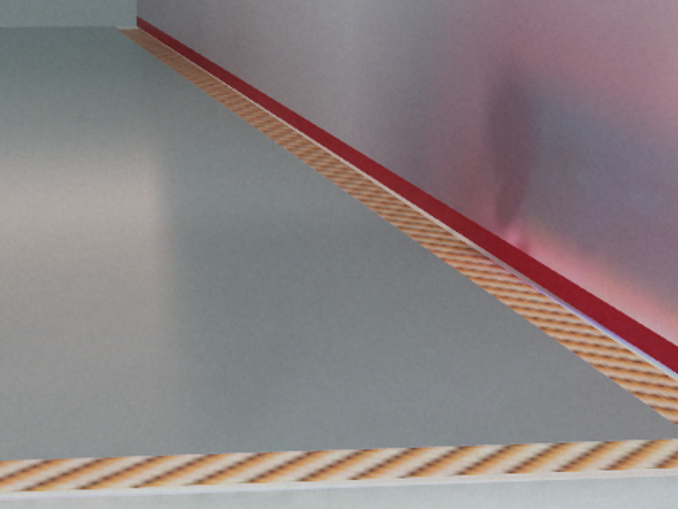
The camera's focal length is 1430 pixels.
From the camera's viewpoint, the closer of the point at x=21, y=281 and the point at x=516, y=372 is the point at x=516, y=372.
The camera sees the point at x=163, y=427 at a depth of 180 cm.
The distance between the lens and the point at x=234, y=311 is 224 cm.
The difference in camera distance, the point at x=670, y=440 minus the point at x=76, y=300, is -51 cm.
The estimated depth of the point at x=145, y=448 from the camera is 174 cm.
